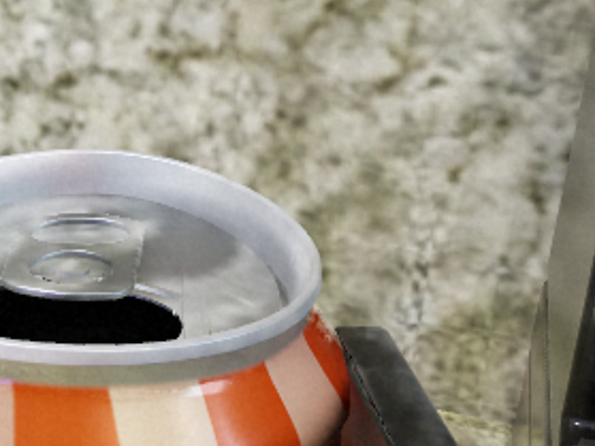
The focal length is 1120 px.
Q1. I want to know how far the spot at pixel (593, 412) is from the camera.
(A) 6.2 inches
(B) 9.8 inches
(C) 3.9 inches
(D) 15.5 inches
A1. B

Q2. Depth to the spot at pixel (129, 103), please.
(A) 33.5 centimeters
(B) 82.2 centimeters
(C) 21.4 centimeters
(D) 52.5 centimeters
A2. A

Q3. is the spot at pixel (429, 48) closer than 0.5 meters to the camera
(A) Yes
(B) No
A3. A

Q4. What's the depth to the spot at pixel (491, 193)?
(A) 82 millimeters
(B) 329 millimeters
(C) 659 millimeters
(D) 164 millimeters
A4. B

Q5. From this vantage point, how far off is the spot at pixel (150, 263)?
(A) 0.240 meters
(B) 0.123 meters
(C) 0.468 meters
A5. B

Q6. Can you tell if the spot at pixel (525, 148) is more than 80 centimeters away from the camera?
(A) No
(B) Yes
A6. A

